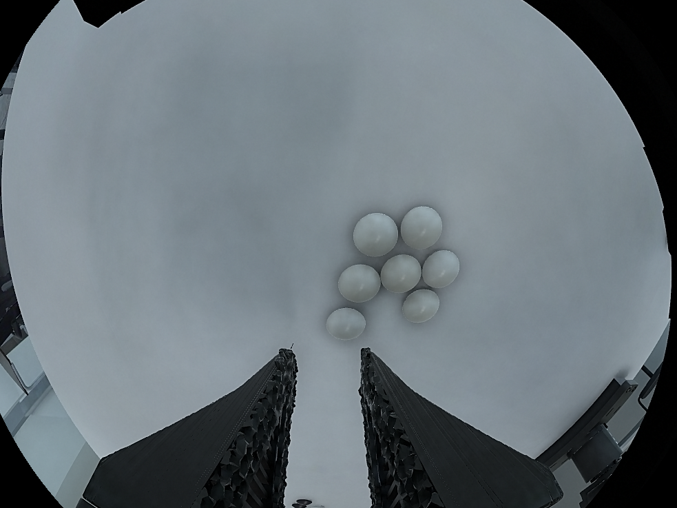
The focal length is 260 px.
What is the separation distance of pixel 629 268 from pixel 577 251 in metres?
0.089

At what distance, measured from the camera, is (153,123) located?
8.1cm

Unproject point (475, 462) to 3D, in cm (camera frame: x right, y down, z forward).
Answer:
(2.1, 3.3, 2.8)

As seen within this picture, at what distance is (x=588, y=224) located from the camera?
98mm

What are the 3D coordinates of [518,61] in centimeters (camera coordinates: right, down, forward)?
(7.8, -8.4, 7.3)

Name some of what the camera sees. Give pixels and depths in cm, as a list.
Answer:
- white go stone [346, 327]: 10.7 cm

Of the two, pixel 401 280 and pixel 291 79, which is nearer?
pixel 291 79

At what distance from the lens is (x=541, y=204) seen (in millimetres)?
95

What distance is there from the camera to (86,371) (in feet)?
0.449

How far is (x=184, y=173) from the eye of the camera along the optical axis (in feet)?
0.294

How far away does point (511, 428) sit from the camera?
16.2cm

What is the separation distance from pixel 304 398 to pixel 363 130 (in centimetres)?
13.7

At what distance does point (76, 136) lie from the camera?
7.8 centimetres

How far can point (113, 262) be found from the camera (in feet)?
0.336

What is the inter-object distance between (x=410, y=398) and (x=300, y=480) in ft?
0.740

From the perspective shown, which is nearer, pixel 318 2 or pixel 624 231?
pixel 318 2

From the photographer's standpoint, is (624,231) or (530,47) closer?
(530,47)

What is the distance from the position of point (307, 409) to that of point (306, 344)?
2.09 inches
